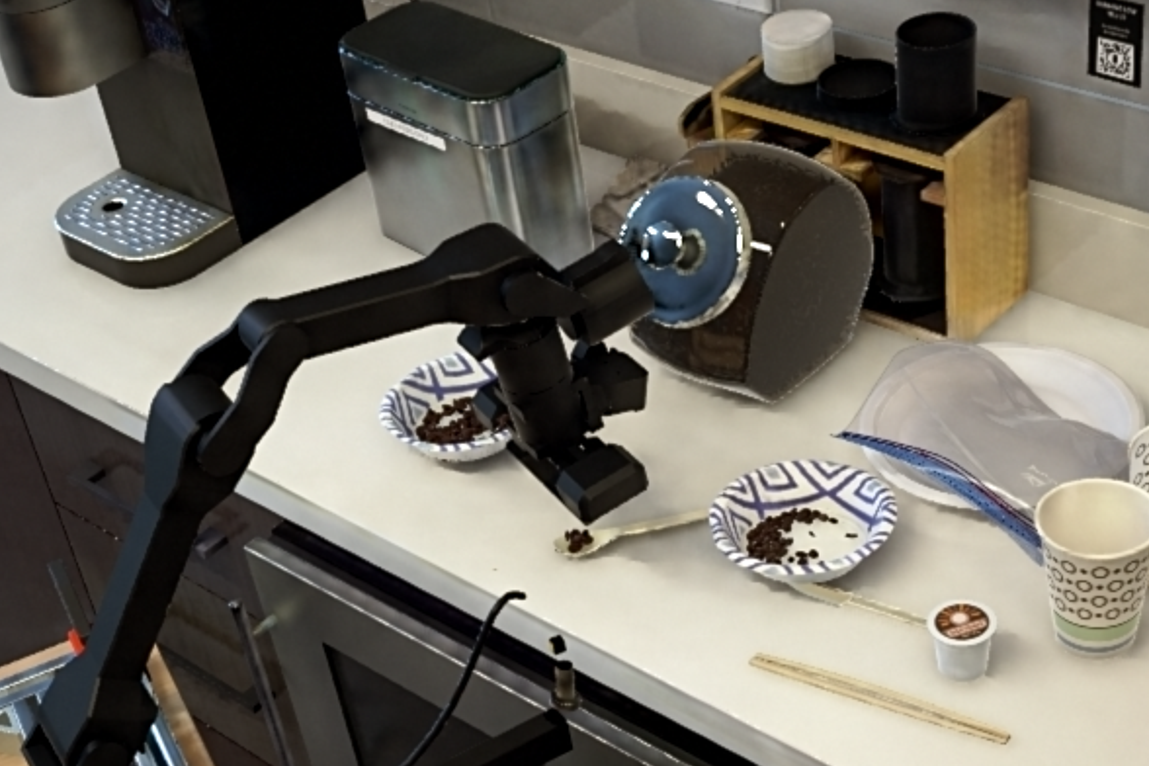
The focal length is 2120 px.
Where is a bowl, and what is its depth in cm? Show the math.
Position in the image: (761, 497)
Opposite edges: (709, 521), (894, 521)
Size in pixels = 894 − 709 = 185 px
True size ≈ 14.9 cm
Distance from the camera = focal length × true size ÷ size in pixels = 2120 × 14.9 ÷ 185 = 170.7 cm
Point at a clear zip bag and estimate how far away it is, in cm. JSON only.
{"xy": [997, 454], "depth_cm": 165.0}
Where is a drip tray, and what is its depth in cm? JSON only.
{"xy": [108, 237], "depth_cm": 221.6}
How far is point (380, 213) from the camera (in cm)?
219.3
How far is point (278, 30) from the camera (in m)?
2.164
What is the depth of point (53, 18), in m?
2.068
